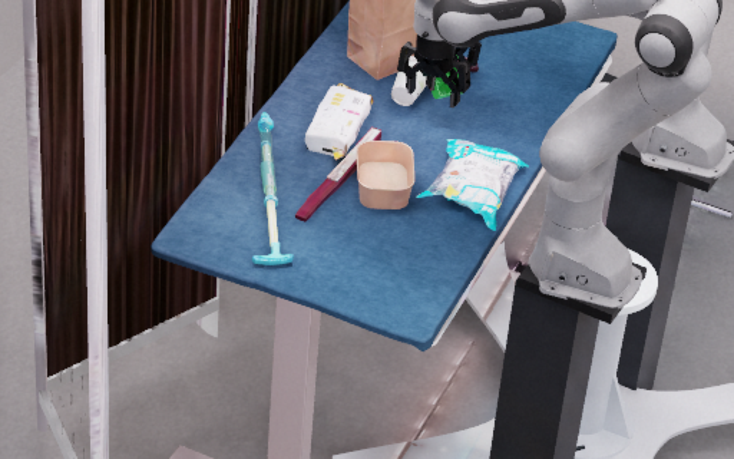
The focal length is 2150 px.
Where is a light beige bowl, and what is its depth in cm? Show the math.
Position in the image: (384, 191)
Endpoints: (357, 174), (414, 174)
Size in the image = 414 - 357 = 57 px
True size ≈ 12.2 cm
Distance = focal length * true size / size in the image = 2150 * 12.2 / 57 = 460.2 cm
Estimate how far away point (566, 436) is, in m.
4.492
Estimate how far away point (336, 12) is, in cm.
532.4
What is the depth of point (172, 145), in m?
4.661
